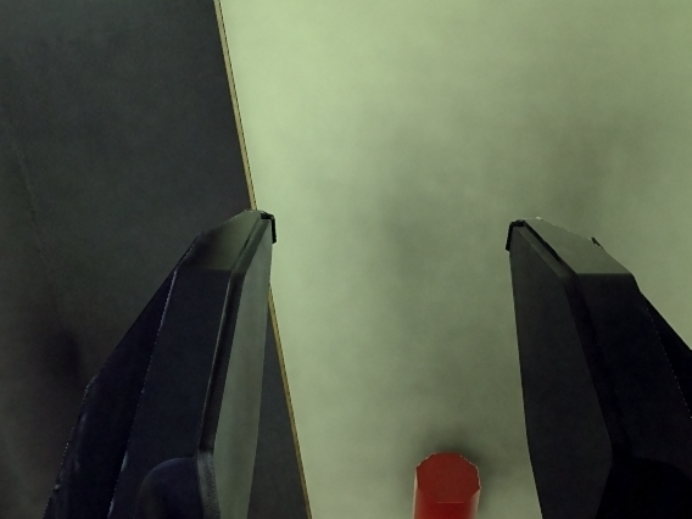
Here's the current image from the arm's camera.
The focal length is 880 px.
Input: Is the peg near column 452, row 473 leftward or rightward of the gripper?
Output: right
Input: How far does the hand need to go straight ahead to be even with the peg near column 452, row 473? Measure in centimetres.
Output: 3.6 cm
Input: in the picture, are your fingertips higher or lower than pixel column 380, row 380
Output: higher
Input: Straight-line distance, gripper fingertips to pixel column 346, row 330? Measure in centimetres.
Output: 8.5 cm
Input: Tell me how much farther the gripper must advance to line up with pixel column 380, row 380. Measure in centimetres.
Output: 5.1 cm
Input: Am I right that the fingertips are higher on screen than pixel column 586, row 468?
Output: yes
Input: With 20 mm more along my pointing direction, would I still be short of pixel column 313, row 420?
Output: yes
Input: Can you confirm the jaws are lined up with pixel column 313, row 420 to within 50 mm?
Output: no
